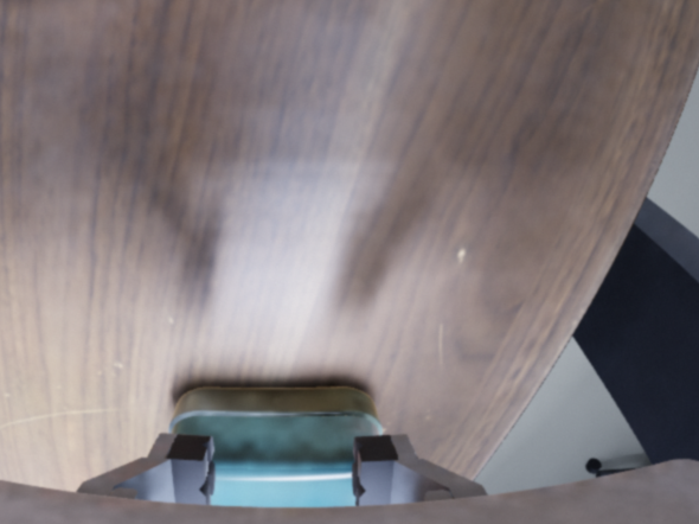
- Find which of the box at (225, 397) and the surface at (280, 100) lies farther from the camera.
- the box at (225, 397)
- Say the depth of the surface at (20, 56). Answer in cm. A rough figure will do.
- 13 cm
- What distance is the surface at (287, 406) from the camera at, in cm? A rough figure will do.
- 19 cm
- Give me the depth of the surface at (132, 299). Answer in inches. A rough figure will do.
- 7 in
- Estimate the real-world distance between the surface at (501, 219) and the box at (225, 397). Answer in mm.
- 119 mm
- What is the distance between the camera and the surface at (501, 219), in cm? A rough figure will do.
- 18 cm
